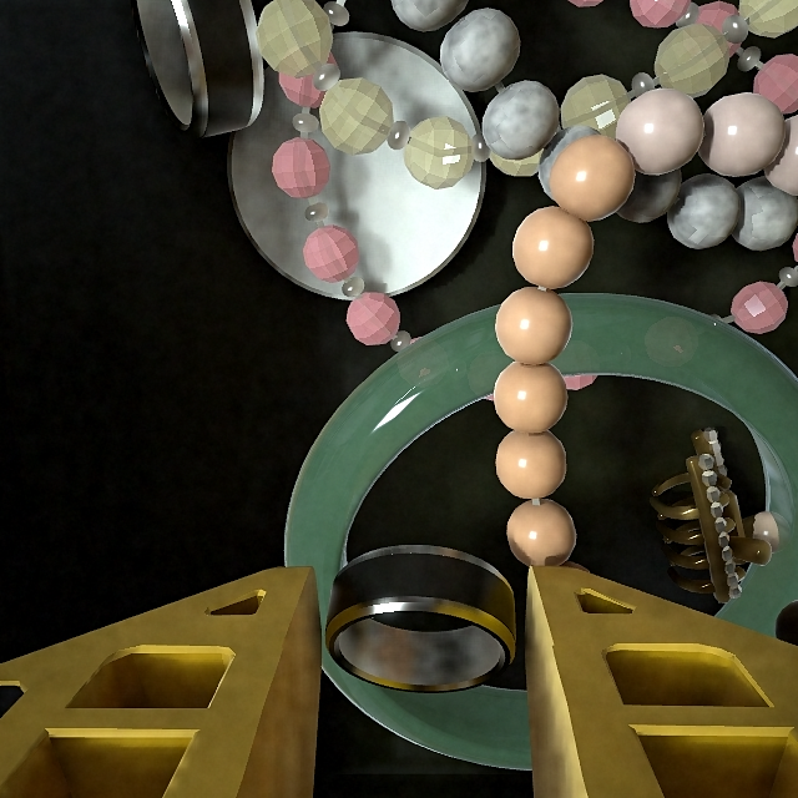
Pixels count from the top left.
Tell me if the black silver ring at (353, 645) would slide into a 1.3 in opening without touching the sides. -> yes
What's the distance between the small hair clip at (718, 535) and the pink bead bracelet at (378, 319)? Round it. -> around 2 in
